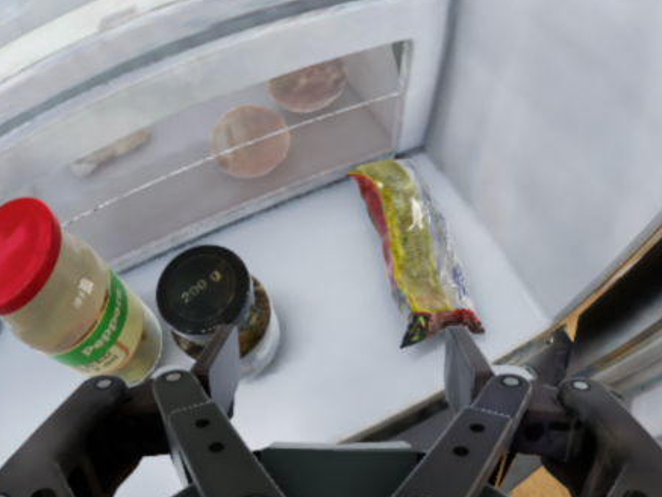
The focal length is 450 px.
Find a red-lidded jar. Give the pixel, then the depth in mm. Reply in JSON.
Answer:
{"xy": [76, 299], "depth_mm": 217}

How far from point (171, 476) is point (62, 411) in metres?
0.233

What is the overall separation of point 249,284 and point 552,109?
0.208m

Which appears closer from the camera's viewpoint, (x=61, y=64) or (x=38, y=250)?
(x=38, y=250)

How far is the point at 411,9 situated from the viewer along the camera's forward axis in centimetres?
26.5

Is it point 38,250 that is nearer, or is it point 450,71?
point 38,250

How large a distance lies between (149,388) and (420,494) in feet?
0.263

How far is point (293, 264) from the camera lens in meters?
0.363

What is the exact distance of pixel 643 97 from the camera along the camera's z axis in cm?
17.3

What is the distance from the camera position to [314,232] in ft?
1.239

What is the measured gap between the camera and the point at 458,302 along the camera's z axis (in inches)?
11.92

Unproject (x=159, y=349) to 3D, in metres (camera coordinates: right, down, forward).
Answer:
(-0.129, 0.074, 0.316)

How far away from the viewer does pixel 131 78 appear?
229 mm

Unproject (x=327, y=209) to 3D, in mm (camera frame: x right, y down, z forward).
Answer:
(-3, -33, 389)

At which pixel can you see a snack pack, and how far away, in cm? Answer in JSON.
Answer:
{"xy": [400, 229], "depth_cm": 33.8}

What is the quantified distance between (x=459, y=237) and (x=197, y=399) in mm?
310

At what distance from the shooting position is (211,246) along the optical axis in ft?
0.880

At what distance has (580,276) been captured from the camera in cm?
27.3

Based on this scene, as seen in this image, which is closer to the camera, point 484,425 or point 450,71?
point 484,425
